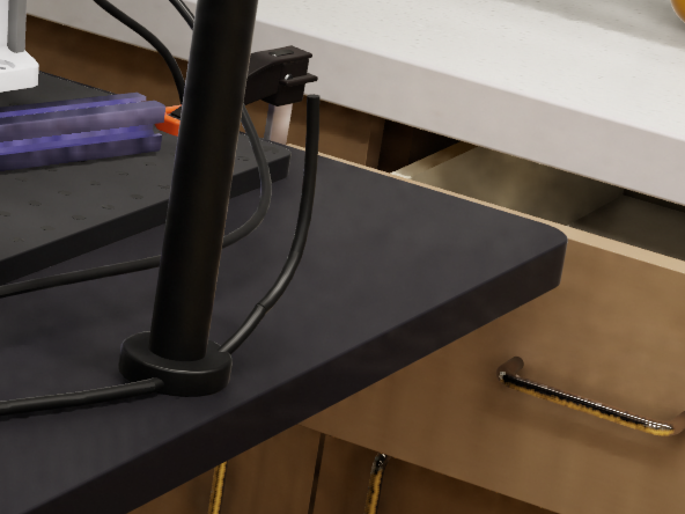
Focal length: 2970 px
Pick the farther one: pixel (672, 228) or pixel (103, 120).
pixel (672, 228)

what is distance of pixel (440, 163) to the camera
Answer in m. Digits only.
1.79

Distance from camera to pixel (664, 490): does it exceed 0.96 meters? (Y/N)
Y

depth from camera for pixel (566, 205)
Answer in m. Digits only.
2.01

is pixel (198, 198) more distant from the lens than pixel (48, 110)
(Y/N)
N

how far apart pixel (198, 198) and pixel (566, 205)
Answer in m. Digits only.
0.81

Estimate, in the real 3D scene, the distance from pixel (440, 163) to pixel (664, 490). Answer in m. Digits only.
0.28

